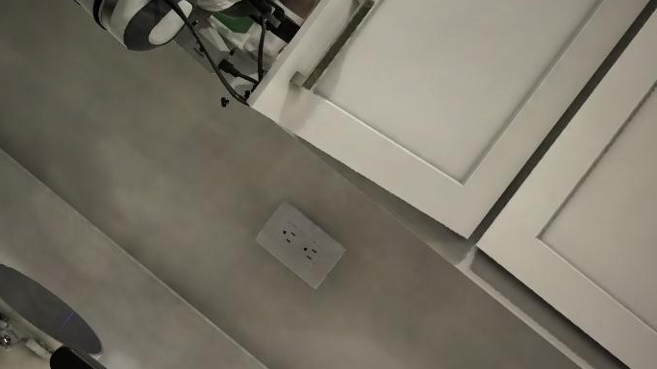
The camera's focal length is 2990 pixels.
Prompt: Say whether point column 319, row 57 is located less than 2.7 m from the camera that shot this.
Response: no

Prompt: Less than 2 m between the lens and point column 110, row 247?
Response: no

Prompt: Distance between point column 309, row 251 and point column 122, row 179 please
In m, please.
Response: 0.30 m

